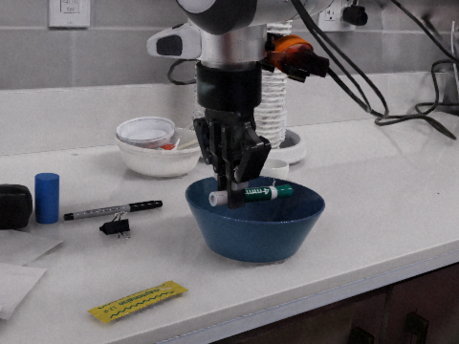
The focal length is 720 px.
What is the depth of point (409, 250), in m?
0.969
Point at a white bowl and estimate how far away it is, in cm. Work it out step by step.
Pixel: (147, 158)
Opposite edges: (120, 152), (196, 162)
Size in pixels = √((196 - 120)² + (162 - 152)²) = 77 px
Actual size ≈ 12.1 cm
Distance = focal length × actual size / size in pixels = 720 × 12.1 / 77 = 113.1 cm
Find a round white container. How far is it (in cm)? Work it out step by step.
Pixel: (141, 134)
Opposite edges: (116, 129), (173, 129)
Size in pixels = 173 - 116 = 57 px
Actual size ≈ 9.2 cm
Distance = focal length × actual size / size in pixels = 720 × 9.2 / 57 = 116.2 cm
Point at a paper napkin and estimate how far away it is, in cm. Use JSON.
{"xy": [3, 247], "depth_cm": 83.9}
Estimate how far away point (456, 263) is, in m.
1.062
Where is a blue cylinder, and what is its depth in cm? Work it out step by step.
Pixel: (43, 189)
Opposite edges: (46, 173), (46, 224)
Size in pixels = 224 - 173 = 51 px
Actual size ≈ 6.5 cm
Distance = focal length × actual size / size in pixels = 720 × 6.5 / 51 = 91.8 cm
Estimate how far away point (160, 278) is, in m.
0.813
